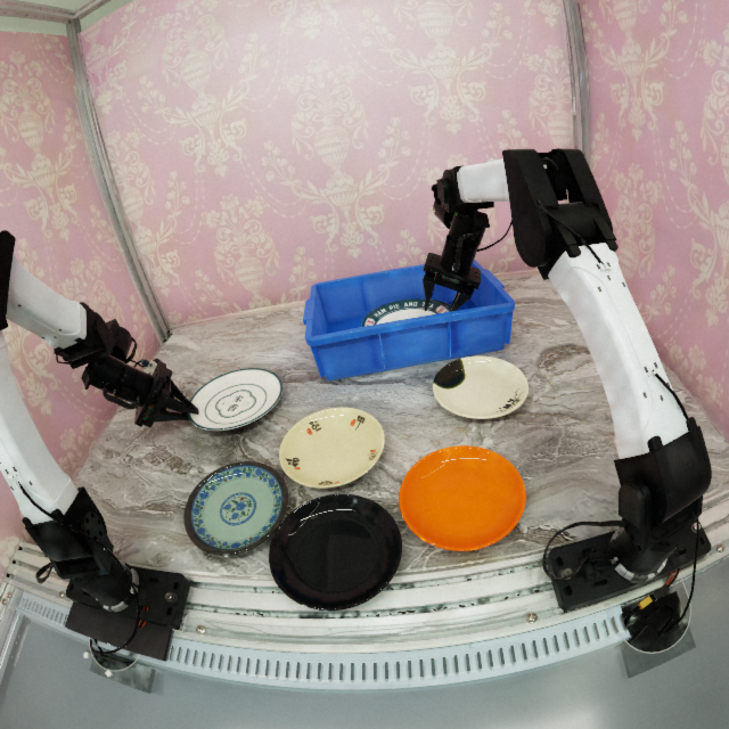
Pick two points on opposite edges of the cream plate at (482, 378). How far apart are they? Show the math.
Actual span ≈ 14.9 cm
Edge pixels: (432, 387), (528, 387)
Span in pixels = 528 - 432 = 96 px
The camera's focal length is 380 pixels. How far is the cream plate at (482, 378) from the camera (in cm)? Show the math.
Depth = focal length × actual span / span in pixels = 380 × 14.9 / 96 = 59.0 cm
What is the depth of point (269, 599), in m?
0.36
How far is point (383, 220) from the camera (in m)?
0.86
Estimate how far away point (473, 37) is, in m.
0.59
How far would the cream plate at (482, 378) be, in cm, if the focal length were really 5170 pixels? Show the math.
Depth = focal length × actual span / span in pixels = 5170 × 14.9 / 96 = 802.4 cm
